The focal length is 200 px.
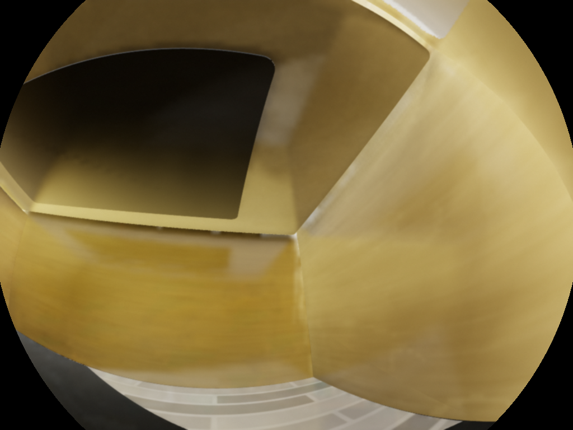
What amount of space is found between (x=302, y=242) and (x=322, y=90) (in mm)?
128

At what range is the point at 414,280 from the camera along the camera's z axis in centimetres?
6.3

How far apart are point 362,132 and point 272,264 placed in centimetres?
12.0

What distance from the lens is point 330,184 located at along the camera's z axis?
0.114m

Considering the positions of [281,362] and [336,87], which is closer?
[336,87]

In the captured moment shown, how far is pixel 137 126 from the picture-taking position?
0.203 ft

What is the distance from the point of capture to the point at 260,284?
5.89 inches

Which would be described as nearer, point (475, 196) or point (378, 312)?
point (475, 196)

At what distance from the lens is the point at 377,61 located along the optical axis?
0.167 feet

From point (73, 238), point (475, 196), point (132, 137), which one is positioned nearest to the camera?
point (475, 196)

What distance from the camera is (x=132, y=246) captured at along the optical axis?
0.421 feet

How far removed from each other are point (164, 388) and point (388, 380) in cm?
13.5

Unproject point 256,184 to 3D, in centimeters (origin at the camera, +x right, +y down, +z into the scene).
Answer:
(-1.6, -1.6, 10.8)

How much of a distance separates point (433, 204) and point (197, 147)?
96mm

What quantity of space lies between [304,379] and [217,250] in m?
0.123

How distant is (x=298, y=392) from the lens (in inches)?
3.70

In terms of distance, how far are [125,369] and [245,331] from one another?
10.1cm

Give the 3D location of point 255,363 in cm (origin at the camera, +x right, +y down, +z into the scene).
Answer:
(-2.2, 10.7, 11.7)

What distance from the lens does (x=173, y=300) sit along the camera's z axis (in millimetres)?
122

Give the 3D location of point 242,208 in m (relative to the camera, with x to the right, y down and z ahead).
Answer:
(-0.028, -0.004, 0.127)

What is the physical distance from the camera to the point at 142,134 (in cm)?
6.6

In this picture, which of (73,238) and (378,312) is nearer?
(378,312)

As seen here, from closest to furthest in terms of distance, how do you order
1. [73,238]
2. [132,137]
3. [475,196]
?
1. [475,196]
2. [132,137]
3. [73,238]
